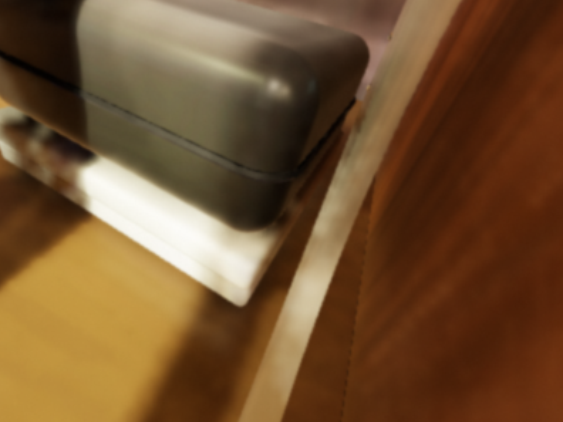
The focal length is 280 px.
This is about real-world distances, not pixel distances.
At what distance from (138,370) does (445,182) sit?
0.07 m

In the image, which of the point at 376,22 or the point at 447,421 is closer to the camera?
the point at 447,421

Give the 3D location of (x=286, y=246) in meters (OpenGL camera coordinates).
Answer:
(0.000, -0.010, -0.097)

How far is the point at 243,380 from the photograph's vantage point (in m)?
0.07

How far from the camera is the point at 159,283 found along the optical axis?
0.247 feet

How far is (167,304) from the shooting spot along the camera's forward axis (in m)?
0.07

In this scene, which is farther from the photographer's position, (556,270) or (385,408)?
(385,408)

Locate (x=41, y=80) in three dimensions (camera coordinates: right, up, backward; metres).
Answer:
(-0.061, 0.033, -0.060)

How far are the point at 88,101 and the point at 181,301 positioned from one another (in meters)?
0.05

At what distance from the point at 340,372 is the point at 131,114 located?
0.07 metres

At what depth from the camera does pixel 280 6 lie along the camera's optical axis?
0.21 metres

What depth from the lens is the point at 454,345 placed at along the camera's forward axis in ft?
0.13

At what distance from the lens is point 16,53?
5.8 cm

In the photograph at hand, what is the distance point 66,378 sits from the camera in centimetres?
5.6

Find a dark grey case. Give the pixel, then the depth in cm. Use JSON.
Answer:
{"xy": [120, 63], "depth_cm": 4.9}

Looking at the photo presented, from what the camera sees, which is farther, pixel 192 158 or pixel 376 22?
pixel 376 22

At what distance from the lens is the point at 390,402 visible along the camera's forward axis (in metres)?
0.05

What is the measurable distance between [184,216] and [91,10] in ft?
0.16
